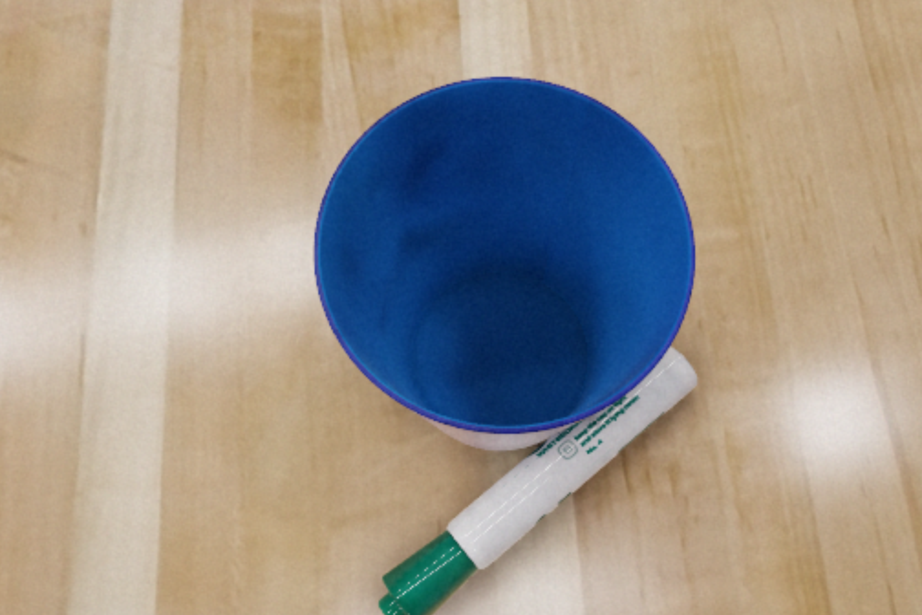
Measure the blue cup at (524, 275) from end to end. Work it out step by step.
True size: about 8.3 cm
Edge pixels: (373, 123), (635, 386)
Size in the image = sqrt((635 - 373)^2 + (386 - 123)^2) = 371 px
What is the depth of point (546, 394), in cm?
24.3
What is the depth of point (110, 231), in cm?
25.6
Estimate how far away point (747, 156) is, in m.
0.275
